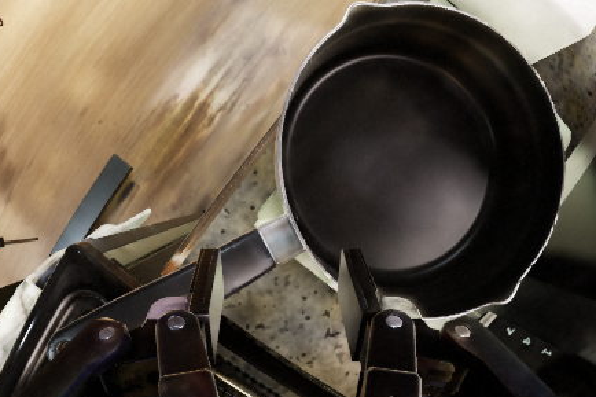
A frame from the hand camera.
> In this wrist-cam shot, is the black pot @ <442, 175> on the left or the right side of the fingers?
right
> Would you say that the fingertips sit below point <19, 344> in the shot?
no
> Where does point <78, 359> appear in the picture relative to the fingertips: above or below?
below
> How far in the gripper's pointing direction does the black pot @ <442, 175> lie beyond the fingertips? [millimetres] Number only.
165
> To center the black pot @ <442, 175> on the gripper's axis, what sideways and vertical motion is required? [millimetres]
right 145 / down 20
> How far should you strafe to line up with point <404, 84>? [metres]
right 0.112
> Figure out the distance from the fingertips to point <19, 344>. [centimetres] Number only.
25.2
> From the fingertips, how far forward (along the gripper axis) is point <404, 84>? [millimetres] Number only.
195
